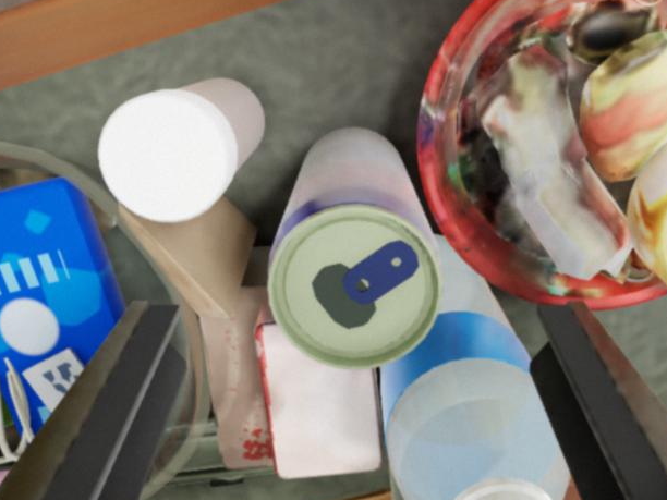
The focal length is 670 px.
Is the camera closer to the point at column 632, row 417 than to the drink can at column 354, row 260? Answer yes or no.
yes
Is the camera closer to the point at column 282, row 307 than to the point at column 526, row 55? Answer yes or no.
yes
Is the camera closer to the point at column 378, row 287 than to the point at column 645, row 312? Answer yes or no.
yes
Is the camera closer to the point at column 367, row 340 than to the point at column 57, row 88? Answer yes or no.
yes
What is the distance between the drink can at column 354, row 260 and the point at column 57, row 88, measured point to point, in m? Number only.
0.238
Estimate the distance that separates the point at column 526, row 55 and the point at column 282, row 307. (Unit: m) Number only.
0.161
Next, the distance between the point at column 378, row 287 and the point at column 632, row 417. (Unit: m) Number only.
0.093
